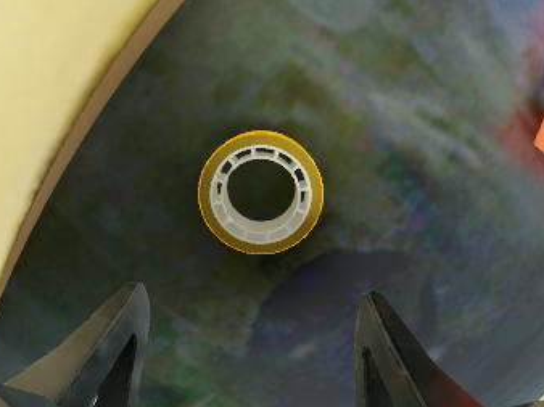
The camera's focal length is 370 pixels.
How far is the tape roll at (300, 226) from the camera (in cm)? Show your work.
Physical span ≈ 4.2 cm
Edge pixels: (217, 237), (304, 150)
Apparent span = √((304 - 217)² + (237 - 150)²) = 123 px
Depth = focal length × physical span / apparent span = 370 × 4.2 / 123 = 12.6 cm
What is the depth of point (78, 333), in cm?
7.4
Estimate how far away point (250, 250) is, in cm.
13.1
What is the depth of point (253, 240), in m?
0.130
